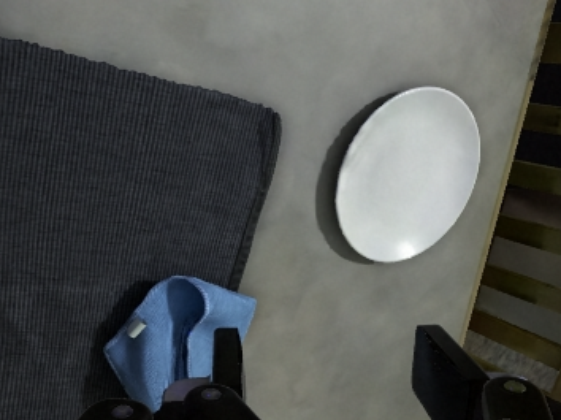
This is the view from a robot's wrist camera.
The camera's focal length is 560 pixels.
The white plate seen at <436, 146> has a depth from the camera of 46 cm.
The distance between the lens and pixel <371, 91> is 42 cm.
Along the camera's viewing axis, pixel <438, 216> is 48 cm out.
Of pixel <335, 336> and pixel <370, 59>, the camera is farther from pixel <335, 336>.
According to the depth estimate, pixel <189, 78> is 35 cm from the camera.
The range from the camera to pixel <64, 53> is 31 cm.
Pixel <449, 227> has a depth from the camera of 48 cm.
